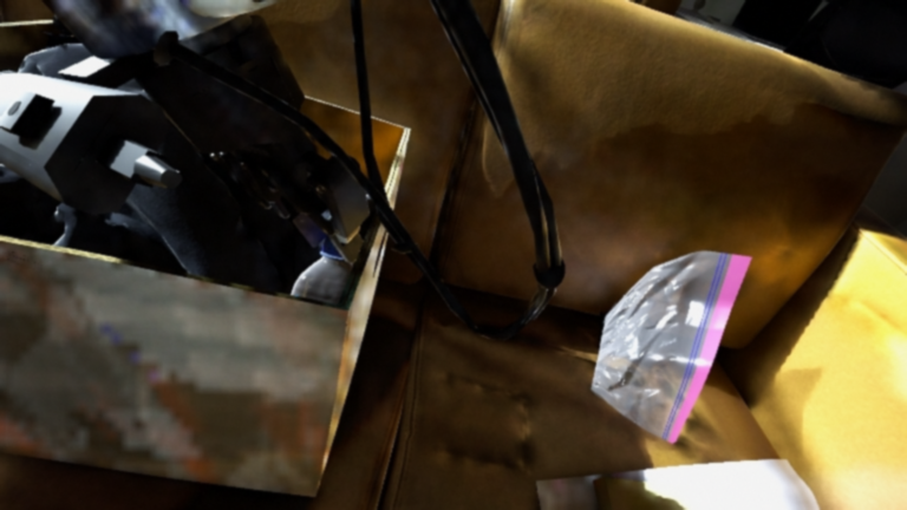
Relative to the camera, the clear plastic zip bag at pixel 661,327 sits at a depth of 47.9 centimeters.
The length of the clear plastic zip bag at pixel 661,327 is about 24.1 centimeters.
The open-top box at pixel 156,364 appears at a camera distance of 21.7 centimeters.
